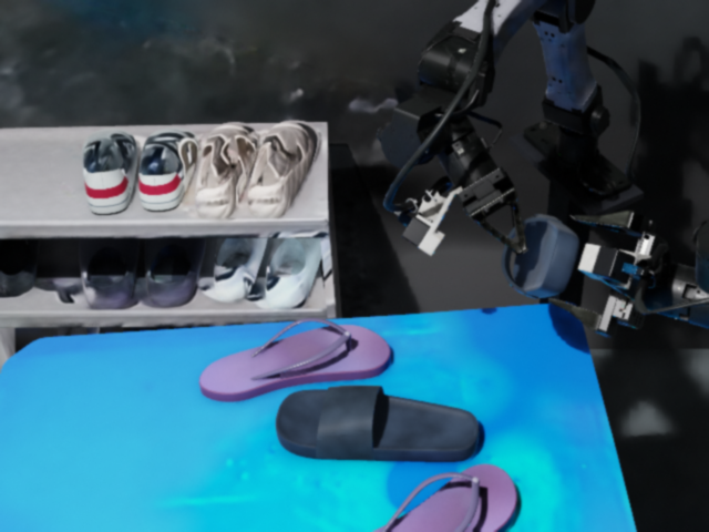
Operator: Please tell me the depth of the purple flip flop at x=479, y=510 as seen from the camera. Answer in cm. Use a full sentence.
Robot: The z-distance from the camera to the purple flip flop at x=479, y=510 is 145cm.
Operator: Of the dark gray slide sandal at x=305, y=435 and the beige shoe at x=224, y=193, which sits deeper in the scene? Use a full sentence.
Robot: Seen from the camera, of the dark gray slide sandal at x=305, y=435 and the beige shoe at x=224, y=193 the further one is the beige shoe.
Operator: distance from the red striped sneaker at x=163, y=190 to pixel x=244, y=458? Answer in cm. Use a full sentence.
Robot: In the real scene, the red striped sneaker at x=163, y=190 and pixel x=244, y=458 are separated by 56cm, point to point.
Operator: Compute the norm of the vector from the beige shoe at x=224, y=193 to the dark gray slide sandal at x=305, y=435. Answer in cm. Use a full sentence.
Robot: Measured in 3D, the distance from the beige shoe at x=224, y=193 to the dark gray slide sandal at x=305, y=435 is 52cm.
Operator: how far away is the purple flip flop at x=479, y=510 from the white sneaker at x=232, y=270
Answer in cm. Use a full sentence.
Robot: The distance separating the white sneaker at x=232, y=270 and the purple flip flop at x=479, y=510 is roughly 77cm.
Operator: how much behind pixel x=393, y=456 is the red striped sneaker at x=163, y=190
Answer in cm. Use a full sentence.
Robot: Depth-wise, the red striped sneaker at x=163, y=190 exceeds pixel x=393, y=456 by 41cm.
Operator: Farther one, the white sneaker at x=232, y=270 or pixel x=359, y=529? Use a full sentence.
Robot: For the white sneaker at x=232, y=270 versus pixel x=359, y=529, the deeper object is the white sneaker at x=232, y=270.
